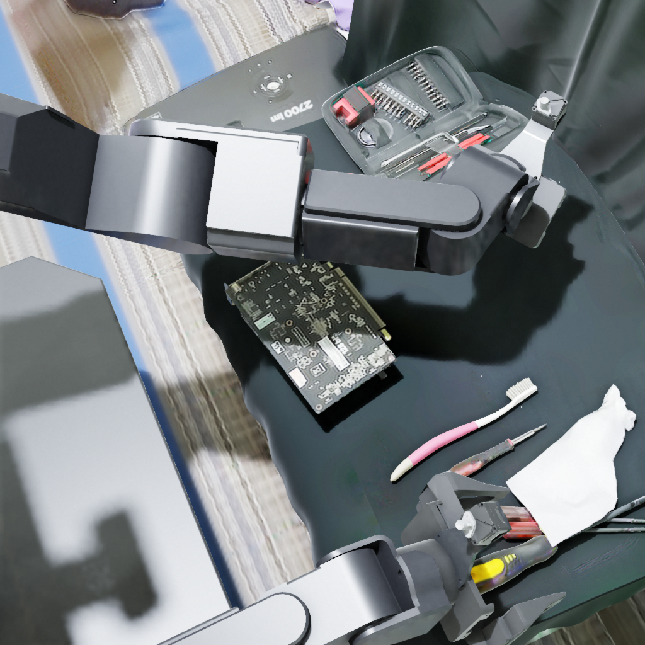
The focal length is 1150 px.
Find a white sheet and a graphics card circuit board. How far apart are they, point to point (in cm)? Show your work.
White sheet: pixel (574, 501), depth ≈ 106.6 cm
Graphics card circuit board: pixel (278, 294), depth ≈ 117.0 cm
Gap in the image plane ≈ 33.9 cm
Depth gap = 117.0 − 106.6 = 10.4 cm
Distance = √(gap in the image plane² + depth gap²) = √(33.9² + 10.4²) = 35.5 cm
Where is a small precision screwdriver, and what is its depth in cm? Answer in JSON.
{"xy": [484, 459], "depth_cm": 110.1}
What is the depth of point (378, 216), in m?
0.976
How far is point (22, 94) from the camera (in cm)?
170.7
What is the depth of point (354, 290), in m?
1.169
